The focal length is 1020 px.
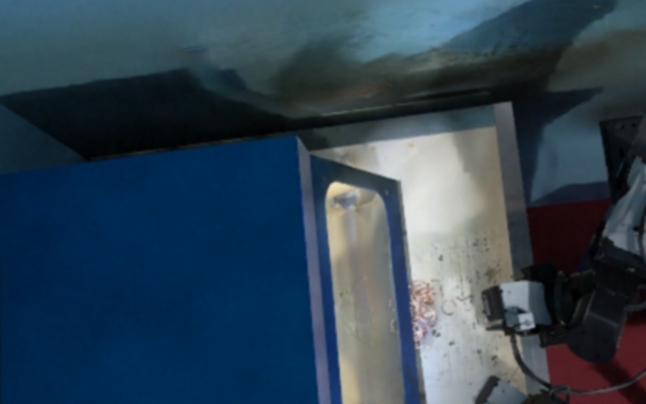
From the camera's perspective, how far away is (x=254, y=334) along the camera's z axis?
40.18 inches

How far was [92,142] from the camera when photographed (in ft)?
5.04

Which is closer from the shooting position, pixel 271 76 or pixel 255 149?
pixel 255 149

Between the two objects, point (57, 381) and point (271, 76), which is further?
point (271, 76)

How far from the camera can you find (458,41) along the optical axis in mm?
1263

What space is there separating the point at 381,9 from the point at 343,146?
0.33 meters

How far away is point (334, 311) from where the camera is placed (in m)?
1.11

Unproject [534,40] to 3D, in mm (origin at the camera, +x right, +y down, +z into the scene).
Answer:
(265, -203, 1281)

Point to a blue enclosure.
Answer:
(102,321)

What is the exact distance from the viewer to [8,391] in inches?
41.32

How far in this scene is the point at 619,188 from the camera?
48.64 inches

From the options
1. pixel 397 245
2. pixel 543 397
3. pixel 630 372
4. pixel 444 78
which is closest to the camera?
pixel 543 397

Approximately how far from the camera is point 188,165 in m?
1.07

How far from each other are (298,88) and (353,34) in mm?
188

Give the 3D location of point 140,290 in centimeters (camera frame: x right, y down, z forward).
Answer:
(-18.8, 9.2, 104.9)

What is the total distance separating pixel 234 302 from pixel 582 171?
3.757ft

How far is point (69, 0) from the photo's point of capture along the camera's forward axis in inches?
41.44

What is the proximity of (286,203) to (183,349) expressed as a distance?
18.1 cm
